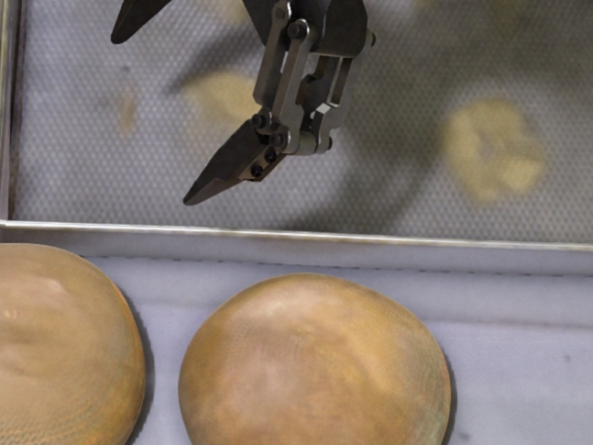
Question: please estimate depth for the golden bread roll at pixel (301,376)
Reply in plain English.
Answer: The range from the camera to the golden bread roll at pixel (301,376) is 81.9 centimetres.

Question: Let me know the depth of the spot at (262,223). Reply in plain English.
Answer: Measured from the camera, the spot at (262,223) is 91.3 centimetres away.

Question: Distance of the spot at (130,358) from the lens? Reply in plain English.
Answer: From where the picture was taken, the spot at (130,358) is about 83.9 centimetres away.

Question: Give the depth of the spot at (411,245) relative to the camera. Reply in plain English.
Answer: The spot at (411,245) lies at roughly 88.3 centimetres from the camera.

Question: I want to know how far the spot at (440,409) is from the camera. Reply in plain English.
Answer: In this image, the depth of the spot at (440,409) is roughly 84.5 centimetres.

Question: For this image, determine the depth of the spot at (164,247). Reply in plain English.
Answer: The z-distance from the camera to the spot at (164,247) is 88.9 centimetres.

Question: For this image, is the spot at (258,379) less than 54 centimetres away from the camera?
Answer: no

